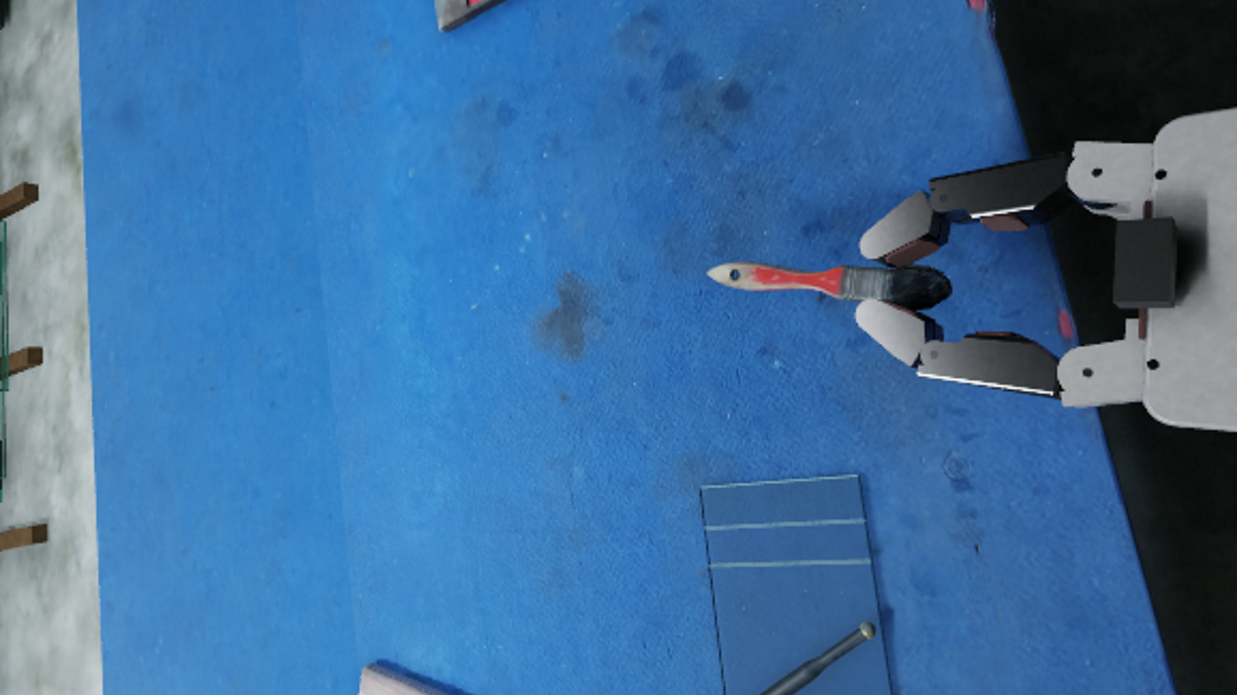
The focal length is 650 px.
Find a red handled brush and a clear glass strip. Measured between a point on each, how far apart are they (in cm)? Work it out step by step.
Red handled brush: at (912, 291), depth ≈ 43.6 cm
Clear glass strip: at (850, 546), depth ≈ 52.2 cm
Difference in the image plane ≈ 20.0 cm
Depth difference = 52.2 − 43.6 = 8.6 cm
Distance = √(difference in the image plane² + depth difference²) = √(20.0² + 8.6²) = 21.8 cm
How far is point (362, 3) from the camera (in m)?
0.794
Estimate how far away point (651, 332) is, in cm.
61.0
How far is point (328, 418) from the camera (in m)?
0.764
